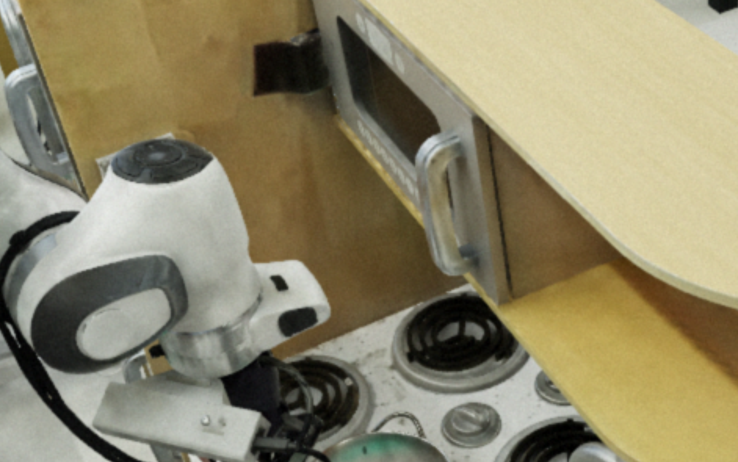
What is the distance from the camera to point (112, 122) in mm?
1106

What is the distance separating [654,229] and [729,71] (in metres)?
0.159

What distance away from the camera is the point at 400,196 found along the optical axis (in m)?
1.077

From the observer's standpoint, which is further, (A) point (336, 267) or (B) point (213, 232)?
(A) point (336, 267)

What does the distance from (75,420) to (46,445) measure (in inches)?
47.49

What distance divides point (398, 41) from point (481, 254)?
0.160 meters

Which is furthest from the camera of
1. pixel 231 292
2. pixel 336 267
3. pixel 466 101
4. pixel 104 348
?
pixel 336 267

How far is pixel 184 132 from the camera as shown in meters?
1.137

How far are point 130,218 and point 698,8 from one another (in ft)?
7.020

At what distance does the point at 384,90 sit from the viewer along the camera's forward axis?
3.411ft

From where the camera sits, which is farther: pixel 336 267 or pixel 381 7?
pixel 336 267

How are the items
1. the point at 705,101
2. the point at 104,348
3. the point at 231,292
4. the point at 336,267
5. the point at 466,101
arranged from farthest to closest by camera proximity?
the point at 336,267 → the point at 231,292 → the point at 104,348 → the point at 466,101 → the point at 705,101

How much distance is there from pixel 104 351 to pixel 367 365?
0.416 meters

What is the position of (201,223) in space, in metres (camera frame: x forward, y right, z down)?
(0.925, -0.116, -0.005)

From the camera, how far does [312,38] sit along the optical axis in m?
1.139

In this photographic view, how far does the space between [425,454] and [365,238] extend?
0.257 metres

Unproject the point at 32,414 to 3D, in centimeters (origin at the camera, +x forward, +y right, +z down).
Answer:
(216.7, -54.8, 29.8)

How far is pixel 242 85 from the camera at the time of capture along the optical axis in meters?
1.136

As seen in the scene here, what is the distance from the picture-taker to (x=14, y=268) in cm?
92.6

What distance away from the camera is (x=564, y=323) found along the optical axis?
920 mm

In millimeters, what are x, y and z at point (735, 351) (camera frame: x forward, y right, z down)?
(872, 237, 78)

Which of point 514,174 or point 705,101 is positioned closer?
point 705,101

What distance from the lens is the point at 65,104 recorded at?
1080 millimetres
